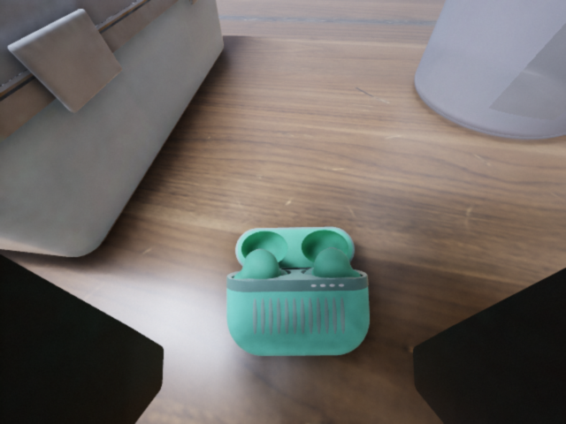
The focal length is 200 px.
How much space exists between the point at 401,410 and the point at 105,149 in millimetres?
190

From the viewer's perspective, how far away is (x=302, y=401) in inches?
3.15

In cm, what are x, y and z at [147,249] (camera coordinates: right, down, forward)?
(-7.9, 2.2, 11.6)

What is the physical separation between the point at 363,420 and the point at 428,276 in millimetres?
71

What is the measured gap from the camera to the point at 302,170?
0.474ft

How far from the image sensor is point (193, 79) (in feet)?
0.629

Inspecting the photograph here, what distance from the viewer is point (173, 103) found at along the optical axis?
167 mm

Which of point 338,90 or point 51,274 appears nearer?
point 51,274

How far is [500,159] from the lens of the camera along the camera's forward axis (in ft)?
0.475

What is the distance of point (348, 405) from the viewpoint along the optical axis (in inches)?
3.11

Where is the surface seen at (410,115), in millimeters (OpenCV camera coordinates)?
(113, -85, 174)

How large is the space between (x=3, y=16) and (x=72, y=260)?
0.108 m

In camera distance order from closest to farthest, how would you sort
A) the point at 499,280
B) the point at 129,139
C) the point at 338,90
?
the point at 499,280
the point at 129,139
the point at 338,90

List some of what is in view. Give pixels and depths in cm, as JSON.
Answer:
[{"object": "earbud", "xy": [267, 261], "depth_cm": 8.0}]

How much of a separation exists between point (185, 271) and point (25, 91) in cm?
9.5

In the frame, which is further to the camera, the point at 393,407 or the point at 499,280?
the point at 499,280

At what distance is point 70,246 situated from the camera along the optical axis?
0.102 m

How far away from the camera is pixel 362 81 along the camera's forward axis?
0.205 m
